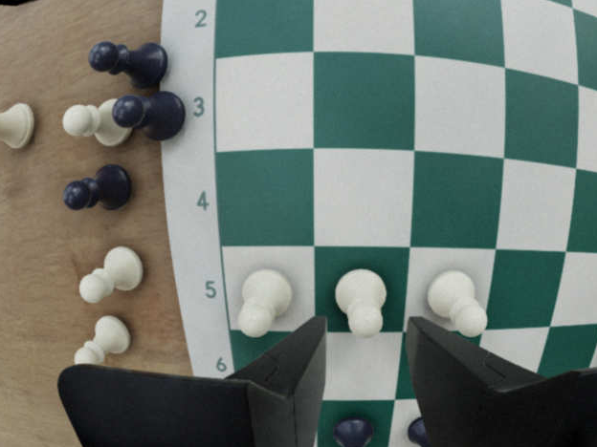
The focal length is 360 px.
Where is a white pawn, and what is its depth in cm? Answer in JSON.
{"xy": [364, 290], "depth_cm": 13.4}
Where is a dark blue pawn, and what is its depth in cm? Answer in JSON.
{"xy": [356, 430], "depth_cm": 16.2}
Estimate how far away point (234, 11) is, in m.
0.112
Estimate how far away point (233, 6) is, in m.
0.111
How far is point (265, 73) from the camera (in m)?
0.121
